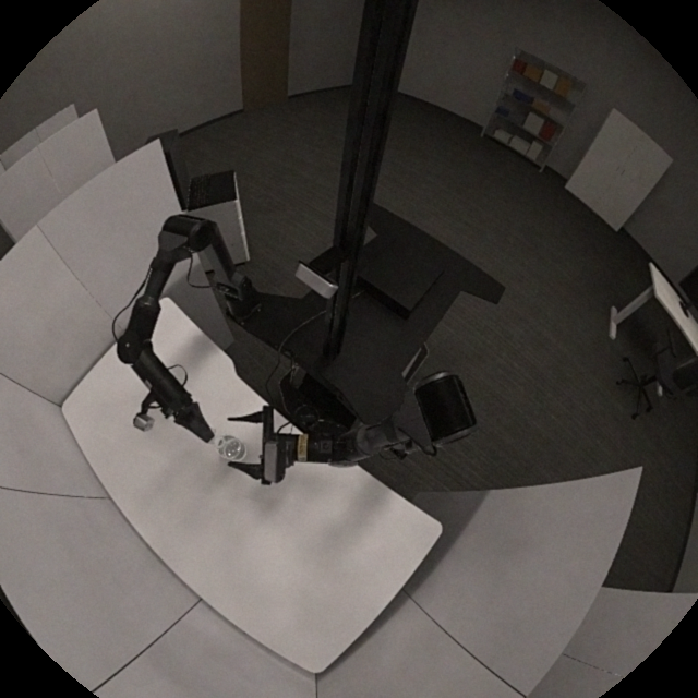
Q1. How far off is pixel (203, 305) from the clear water bottle at (224, 444)? (Unit: inches) Roughly is fine.
A1. 32 inches

Q2. I'd like to know which is nearer the camera: the clear water bottle at (224, 444) or pixel (489, 358).
A2. the clear water bottle at (224, 444)

Q3. Tell me the distance from the camera to pixel (203, 305). (Unit: inches) Roughly is fine.
A3. 47 inches

Q4. What's the length of the vector from pixel (127, 598) to pixel (129, 493)? (Unit: inches) Roughly is fine.
A4. 14 inches

Q5. How much extra distance from the camera does pixel (466, 352) have compared with pixel (129, 493)? (Unit: inches) Roughly is fine.
A5. 48 inches

Q6. Give an estimate of the distance between pixel (526, 598) and pixel (393, 229). (Unit: inches) Roughly is fine.
A6. 49 inches

Q7. I'd like the distance from the camera to pixel (127, 598). (Unit: inches) Roughly is fine.
A7. 13 inches

Q8. Which is nearer to us in this shot, pixel (526, 598) or pixel (393, 229)?
A8. pixel (526, 598)

